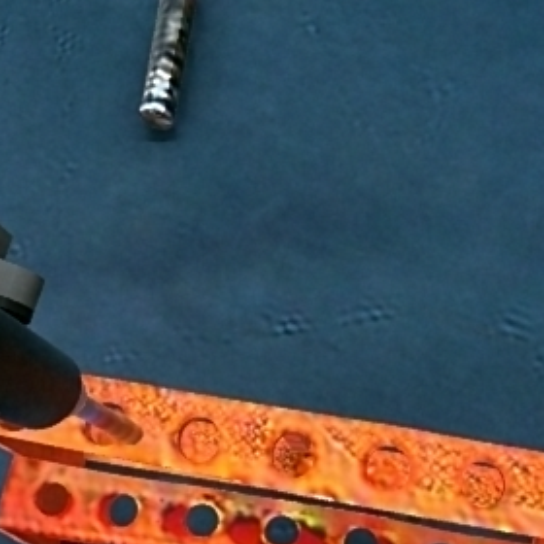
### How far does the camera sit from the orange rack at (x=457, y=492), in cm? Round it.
18 centimeters

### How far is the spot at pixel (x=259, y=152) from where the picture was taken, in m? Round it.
0.32 meters

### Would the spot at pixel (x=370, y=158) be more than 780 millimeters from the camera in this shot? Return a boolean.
false

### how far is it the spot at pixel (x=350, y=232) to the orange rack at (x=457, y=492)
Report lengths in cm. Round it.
15 centimeters

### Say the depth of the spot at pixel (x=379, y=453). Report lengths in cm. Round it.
27 centimeters

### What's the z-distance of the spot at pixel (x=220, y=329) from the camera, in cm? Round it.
30 centimeters

